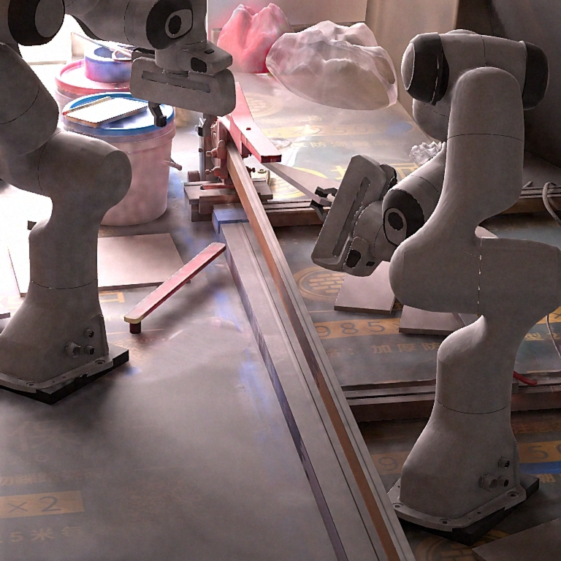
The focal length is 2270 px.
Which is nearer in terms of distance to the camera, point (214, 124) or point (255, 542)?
point (255, 542)

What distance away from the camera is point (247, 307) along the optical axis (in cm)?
393.1

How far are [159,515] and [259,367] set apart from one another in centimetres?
51.3

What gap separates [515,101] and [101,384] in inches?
34.77

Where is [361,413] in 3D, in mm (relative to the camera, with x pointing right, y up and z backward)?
(126, -207, -3547)

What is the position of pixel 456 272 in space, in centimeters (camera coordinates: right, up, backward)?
(24.6, 1.2, -318.2)

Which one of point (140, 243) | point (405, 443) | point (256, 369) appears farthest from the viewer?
point (140, 243)

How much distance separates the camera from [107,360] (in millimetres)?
3714

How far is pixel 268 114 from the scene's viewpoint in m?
4.904

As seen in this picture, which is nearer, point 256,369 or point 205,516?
point 205,516

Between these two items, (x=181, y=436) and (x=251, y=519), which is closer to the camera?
(x=251, y=519)

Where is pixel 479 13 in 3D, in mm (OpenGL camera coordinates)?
(403, 541, -4597)

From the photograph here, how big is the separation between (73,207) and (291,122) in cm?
134.5

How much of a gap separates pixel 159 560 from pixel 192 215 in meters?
1.255

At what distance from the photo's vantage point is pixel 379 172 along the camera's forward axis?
148.80 inches

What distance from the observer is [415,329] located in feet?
12.722

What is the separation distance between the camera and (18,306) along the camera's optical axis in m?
3.968

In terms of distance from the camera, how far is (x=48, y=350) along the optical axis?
363.2 cm

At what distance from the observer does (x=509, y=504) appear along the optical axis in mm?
3293

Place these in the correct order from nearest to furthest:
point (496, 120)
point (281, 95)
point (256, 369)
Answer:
point (496, 120) → point (256, 369) → point (281, 95)

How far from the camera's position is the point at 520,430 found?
355.3 cm

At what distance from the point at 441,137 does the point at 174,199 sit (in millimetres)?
1044

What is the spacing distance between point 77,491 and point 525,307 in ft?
2.371
